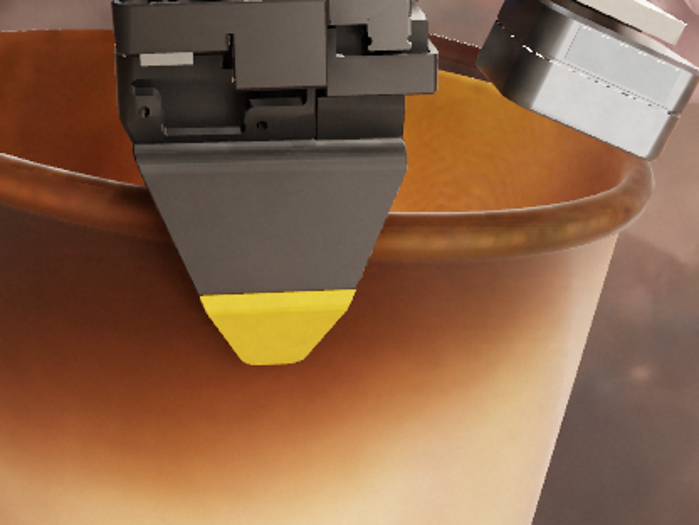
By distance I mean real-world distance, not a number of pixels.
[INFO] Euclidean distance the spot at pixel (484,84) to the spot at pixel (548,31): 237 mm
[INFO] estimated depth of the spot at pixel (523,443): 406 mm
[INFO] range to the spot at pixel (607,177): 459 mm
[INFO] larger camera distance the spot at pixel (484,84) or the spot at pixel (84,337): The spot at pixel (484,84)
